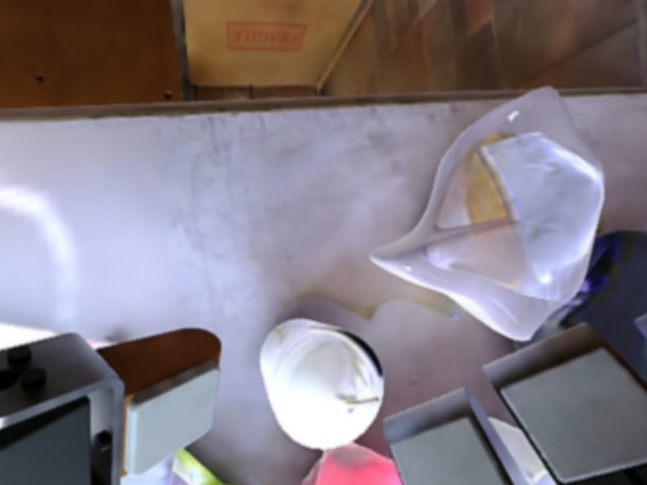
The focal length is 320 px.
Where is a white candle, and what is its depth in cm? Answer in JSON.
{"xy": [333, 407], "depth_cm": 9.3}
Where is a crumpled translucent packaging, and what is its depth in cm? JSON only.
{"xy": [542, 204], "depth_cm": 11.9}
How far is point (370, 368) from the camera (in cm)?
10.6
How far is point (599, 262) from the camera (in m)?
0.14
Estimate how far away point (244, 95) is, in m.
0.66
